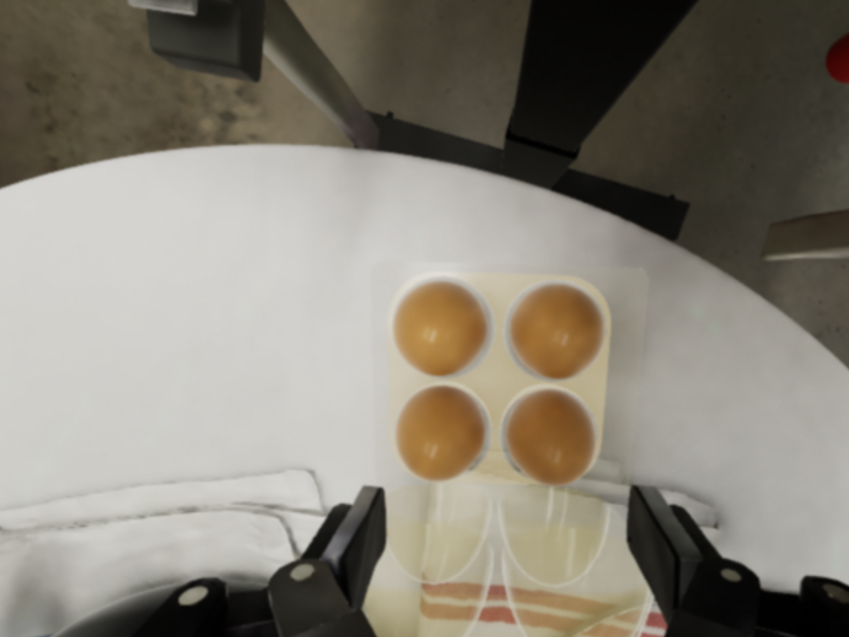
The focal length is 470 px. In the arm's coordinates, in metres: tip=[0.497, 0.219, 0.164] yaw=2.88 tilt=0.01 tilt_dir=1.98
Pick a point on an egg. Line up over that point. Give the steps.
Egg: pixel (437, 446)
Where the gripper would land: (500, 423)
Error right in the image ~ -0.026 m
Error up in the image ~ 0.001 m
Image right, in the arm's axes = (cos(yaw), sin(yaw)) = (cos(2.88), sin(2.88)) = (-0.966, 0.259)
Image up, in the arm's axes = (-sin(yaw), cos(yaw)) = (-0.259, -0.966)
Move = error right * image right + error up * image up = -0.026 * (-0.966, 0.259) + 0.001 * (-0.259, -0.966) = (0.025, -0.008) m
Target = tip + move = (0.497, 0.219) + (0.025, -0.008) = (0.522, 0.211) m
Length of the move = sqrt(0.025**2 + (-0.008)**2) = 0.026 m
Lined up before the move (within 0.02 m)? 0.026 >= 0.02, so no
